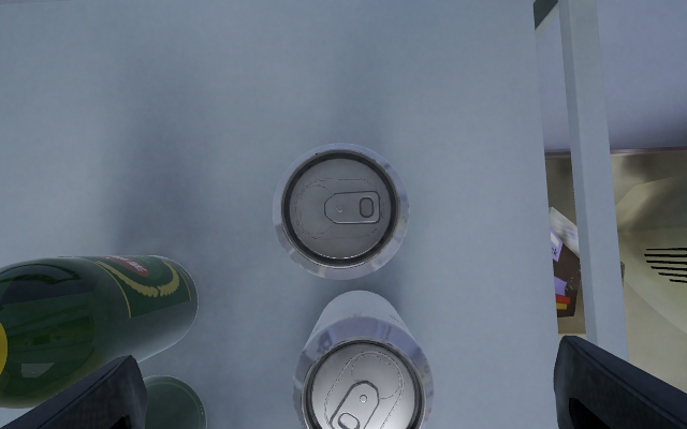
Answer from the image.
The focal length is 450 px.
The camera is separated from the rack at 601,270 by 12.8 in.
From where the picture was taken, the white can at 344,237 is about 8.0 in away.
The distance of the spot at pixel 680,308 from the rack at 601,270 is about 43.9 in.
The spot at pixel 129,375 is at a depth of 3.7 in.
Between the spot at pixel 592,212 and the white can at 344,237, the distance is 8.7 in.
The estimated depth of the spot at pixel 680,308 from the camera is 46.2 in.
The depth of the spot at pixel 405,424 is 7.8 in.
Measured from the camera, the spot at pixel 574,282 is 49.1 in away.
